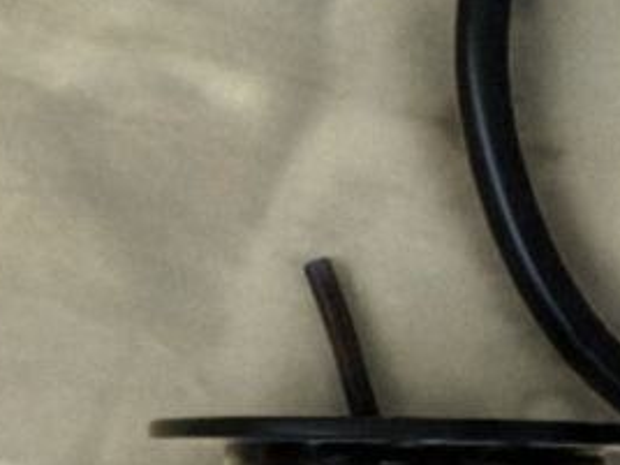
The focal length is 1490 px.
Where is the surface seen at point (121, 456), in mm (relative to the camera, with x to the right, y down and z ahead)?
(-23, 28, 181)

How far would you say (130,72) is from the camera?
7.41 inches

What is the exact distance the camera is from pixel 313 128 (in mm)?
187

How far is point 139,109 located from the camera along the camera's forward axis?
0.187 metres

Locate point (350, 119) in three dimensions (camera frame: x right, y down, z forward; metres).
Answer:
(0.005, -0.014, 0.187)

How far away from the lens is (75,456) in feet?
0.593

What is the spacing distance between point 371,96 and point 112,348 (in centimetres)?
4.5

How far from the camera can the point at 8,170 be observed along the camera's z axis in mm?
186

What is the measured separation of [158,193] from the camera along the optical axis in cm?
18.6

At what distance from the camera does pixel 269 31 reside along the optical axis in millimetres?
189

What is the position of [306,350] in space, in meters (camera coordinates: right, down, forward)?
(0.000, 0.015, 0.183)

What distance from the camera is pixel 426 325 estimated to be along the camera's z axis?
0.601ft

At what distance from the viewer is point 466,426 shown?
12.6 cm
